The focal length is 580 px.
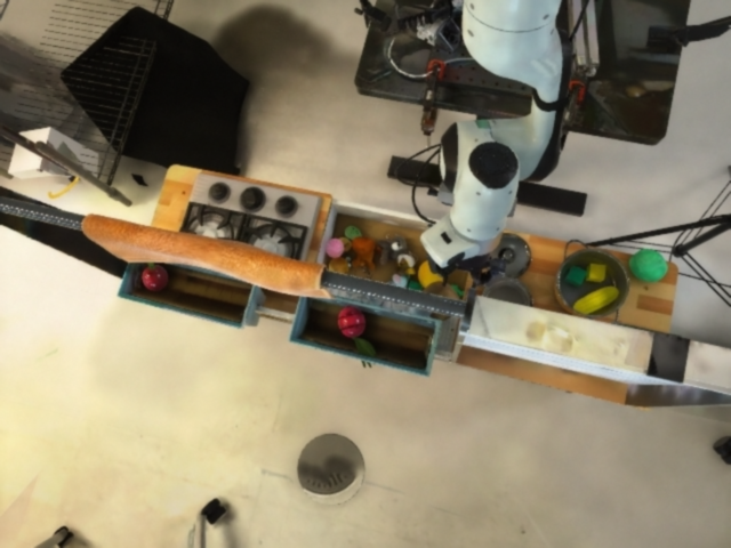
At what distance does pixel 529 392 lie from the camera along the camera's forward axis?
168.8 cm

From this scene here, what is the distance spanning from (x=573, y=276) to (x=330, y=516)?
3.400 feet

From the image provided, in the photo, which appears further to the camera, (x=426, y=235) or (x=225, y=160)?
(x=225, y=160)

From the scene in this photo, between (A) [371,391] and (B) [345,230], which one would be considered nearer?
(B) [345,230]

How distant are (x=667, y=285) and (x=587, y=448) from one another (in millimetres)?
685

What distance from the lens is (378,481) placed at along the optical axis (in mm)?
1697

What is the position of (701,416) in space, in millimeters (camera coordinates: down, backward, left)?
(398, -1617, -942)

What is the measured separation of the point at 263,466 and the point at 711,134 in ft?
5.559

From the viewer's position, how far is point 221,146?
6.281 ft

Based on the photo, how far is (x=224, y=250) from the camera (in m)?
0.726

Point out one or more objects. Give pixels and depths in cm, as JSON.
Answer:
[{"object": "light stand", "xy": [675, 252], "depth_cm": 159.1}, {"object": "orange brown towel", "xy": [155, 249], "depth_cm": 75.1}, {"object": "red toy", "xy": [351, 316], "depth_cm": 104.7}, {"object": "yellow corn", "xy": [609, 297], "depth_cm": 112.0}]

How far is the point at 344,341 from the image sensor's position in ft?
3.517

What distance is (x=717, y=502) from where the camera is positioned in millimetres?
1572

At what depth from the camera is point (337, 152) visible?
1.906 m

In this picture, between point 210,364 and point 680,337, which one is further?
point 210,364

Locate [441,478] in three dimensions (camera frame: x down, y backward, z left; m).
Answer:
(0.595, -1.676, -0.220)

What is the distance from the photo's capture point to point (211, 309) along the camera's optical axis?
1106 millimetres

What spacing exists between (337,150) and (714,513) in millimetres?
1523
